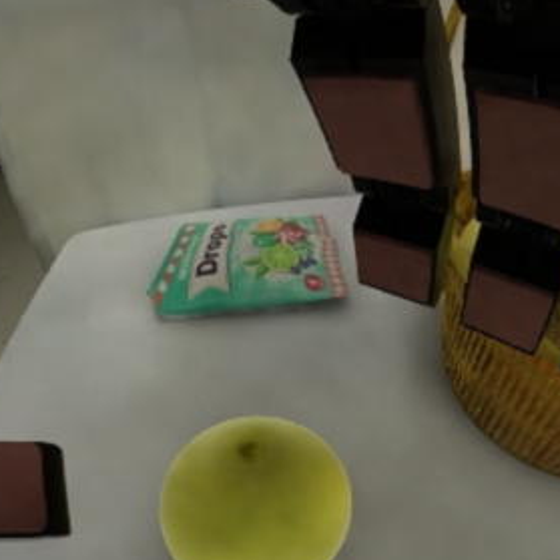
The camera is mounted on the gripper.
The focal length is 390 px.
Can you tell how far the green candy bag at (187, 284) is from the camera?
29.5 centimetres.
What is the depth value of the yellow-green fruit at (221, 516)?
9.9 centimetres.
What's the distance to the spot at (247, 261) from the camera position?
30.4 centimetres.
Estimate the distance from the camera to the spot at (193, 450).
12.1 centimetres.
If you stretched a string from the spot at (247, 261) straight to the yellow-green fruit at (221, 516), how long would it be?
22.1 centimetres.
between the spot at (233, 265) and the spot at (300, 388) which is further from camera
The spot at (233, 265).
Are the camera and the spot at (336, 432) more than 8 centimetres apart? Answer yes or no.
Yes.
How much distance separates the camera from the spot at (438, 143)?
7.5 centimetres.
